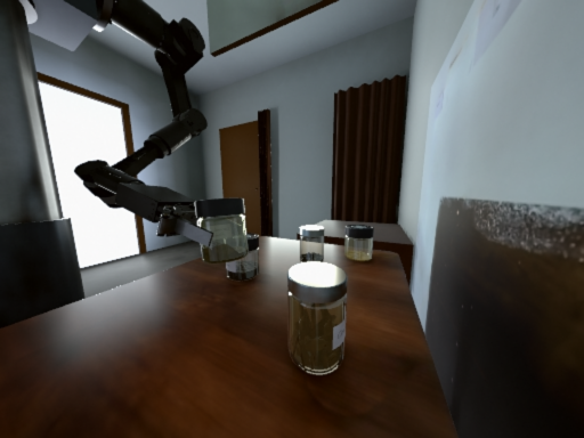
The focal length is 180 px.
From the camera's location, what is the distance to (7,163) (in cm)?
31.8

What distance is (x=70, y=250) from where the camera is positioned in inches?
15.76

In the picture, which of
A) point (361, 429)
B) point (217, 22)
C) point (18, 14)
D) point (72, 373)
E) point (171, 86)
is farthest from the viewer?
point (171, 86)

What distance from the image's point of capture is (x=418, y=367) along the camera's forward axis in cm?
21.9

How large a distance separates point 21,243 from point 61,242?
5.2 cm

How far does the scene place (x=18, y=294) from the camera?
33.1cm

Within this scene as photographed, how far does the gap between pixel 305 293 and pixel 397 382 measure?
0.489ft

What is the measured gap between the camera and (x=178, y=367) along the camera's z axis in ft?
0.72

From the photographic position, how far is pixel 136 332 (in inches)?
10.92

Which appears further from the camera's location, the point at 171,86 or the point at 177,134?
the point at 171,86

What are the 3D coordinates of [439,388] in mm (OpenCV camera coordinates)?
(164, 188, 196)

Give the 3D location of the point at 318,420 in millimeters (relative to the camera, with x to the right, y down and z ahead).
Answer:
(26, 193, 168)

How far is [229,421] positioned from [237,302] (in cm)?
19.2

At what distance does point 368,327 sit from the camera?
28.4 centimetres

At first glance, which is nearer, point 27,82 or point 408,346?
point 408,346

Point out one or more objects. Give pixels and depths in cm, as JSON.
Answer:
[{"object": "yellow powder jar", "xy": [361, 251], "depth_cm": 55.5}]

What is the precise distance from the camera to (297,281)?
0.675ft

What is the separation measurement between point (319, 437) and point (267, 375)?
0.08 meters
